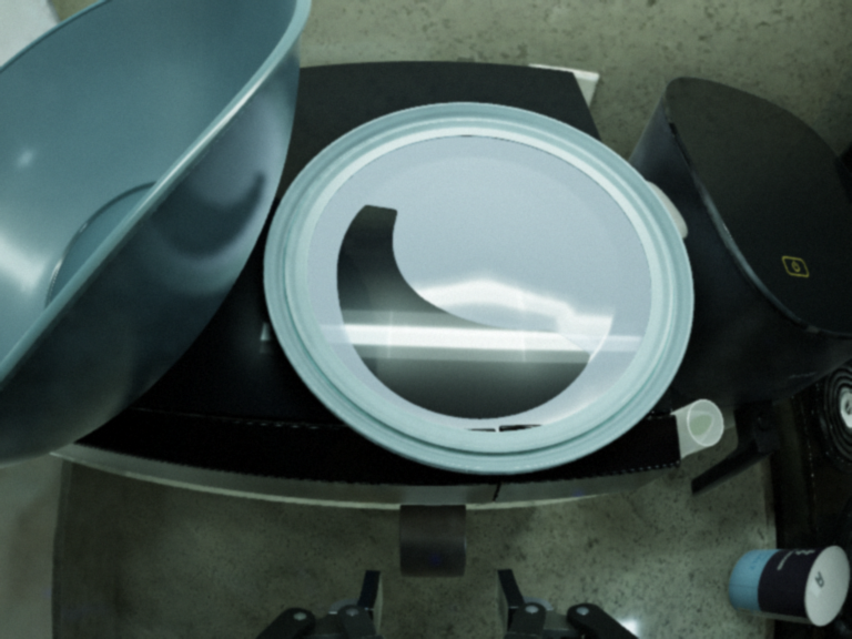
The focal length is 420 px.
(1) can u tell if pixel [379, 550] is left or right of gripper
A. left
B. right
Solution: A
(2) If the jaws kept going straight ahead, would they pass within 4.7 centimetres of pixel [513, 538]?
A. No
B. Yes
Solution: A
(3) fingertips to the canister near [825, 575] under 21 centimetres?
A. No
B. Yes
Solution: A
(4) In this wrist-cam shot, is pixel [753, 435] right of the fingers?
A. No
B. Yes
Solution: B
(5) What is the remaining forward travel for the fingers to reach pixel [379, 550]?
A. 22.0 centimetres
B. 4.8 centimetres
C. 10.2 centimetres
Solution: A
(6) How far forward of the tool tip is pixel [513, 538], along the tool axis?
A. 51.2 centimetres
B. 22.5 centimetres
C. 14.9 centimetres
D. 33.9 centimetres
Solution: B
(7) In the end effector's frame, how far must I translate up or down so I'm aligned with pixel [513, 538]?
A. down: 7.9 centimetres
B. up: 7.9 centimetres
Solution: A
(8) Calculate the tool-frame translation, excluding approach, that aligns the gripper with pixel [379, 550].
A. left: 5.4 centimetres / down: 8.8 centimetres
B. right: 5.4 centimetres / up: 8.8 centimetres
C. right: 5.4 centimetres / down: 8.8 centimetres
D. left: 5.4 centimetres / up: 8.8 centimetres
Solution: A
